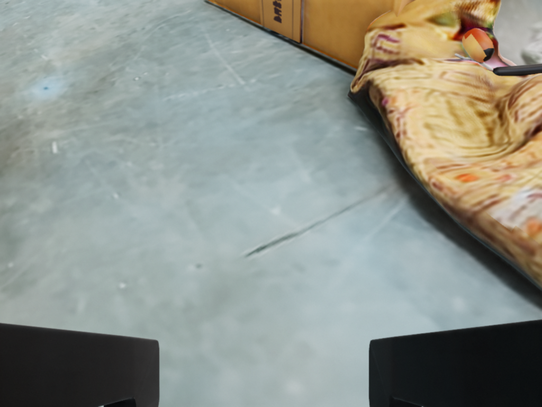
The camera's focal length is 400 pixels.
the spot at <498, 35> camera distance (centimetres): 32
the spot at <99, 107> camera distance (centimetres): 30
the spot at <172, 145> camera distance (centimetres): 27
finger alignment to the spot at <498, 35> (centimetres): 18 right, then 16 up
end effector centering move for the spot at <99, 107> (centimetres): 13 left, then 10 up
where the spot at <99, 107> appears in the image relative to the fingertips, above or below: above
